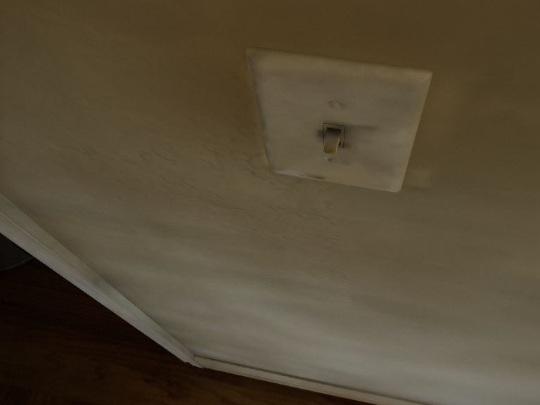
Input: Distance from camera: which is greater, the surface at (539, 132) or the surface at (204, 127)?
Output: the surface at (204, 127)
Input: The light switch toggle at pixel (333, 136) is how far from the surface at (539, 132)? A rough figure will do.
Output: 0.10 meters
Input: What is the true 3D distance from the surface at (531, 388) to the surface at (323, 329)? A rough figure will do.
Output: 0.34 meters
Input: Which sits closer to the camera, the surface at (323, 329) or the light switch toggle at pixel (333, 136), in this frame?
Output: the light switch toggle at pixel (333, 136)
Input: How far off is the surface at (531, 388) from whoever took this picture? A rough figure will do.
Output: 0.94 meters
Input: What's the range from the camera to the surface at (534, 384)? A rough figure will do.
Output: 0.91 meters
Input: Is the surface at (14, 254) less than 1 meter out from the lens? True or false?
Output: false
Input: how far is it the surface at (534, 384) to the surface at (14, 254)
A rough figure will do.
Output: 1.30 meters
